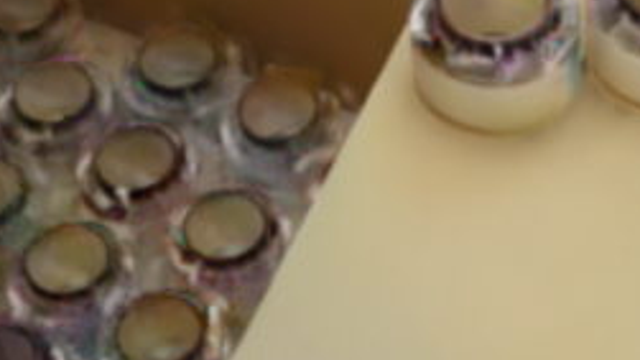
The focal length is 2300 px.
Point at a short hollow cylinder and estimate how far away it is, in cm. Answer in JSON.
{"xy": [161, 154], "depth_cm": 104.8}
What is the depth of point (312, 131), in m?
1.041
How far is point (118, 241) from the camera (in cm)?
101.3
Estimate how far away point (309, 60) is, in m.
1.074
